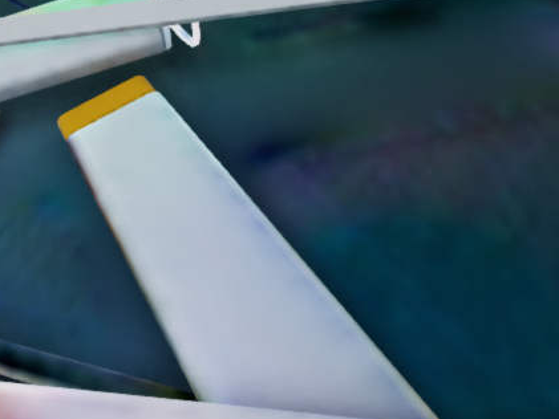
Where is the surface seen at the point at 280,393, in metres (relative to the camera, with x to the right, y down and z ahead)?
(-0.002, 0.027, 0.062)

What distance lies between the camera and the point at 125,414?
5.1cm

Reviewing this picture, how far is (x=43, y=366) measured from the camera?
6.7cm

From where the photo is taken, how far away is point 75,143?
0.292 feet

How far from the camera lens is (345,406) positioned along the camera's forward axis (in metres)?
0.062

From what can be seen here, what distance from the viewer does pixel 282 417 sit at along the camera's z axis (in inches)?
2.10

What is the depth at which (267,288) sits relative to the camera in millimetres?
71

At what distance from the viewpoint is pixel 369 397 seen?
63 millimetres

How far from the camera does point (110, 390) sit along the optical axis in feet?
0.219
